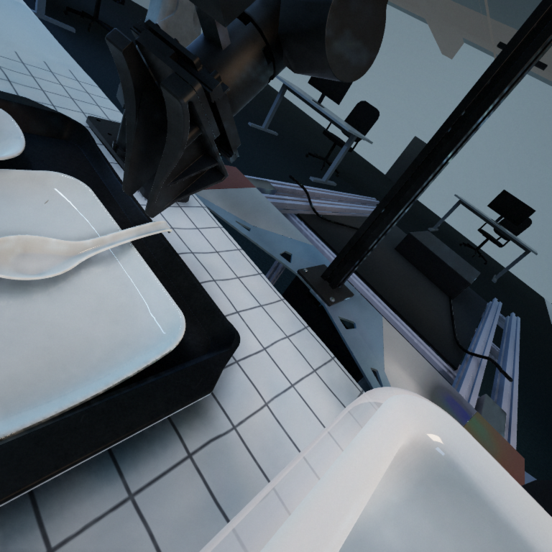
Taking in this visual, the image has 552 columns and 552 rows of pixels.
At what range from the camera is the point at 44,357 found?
0.653 feet

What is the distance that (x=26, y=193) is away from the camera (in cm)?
28.8

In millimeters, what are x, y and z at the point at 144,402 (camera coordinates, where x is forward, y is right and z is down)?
(190, -80, 77)

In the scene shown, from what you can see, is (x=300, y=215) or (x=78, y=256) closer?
(x=78, y=256)

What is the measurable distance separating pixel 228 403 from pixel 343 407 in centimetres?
12.9

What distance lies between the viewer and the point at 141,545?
6.59 inches

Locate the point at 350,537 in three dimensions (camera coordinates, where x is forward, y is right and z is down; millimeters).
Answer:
(141, 34, 119)

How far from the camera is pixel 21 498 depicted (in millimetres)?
157

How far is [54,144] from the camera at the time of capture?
388 millimetres

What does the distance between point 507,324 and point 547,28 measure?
3.148 ft

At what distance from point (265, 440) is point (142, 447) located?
9.3cm

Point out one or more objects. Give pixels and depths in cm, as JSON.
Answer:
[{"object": "dark box", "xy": [437, 254], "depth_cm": 94.8}, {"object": "white spoon", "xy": [29, 259], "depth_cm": 23.8}]

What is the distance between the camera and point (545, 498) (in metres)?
0.21

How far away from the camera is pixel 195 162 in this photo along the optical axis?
0.27m

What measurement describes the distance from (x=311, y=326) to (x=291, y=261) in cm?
49.6

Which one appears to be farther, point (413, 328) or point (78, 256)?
point (413, 328)

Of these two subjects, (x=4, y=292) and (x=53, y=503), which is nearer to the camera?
(x=53, y=503)

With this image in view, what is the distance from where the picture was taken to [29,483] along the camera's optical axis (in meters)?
0.14
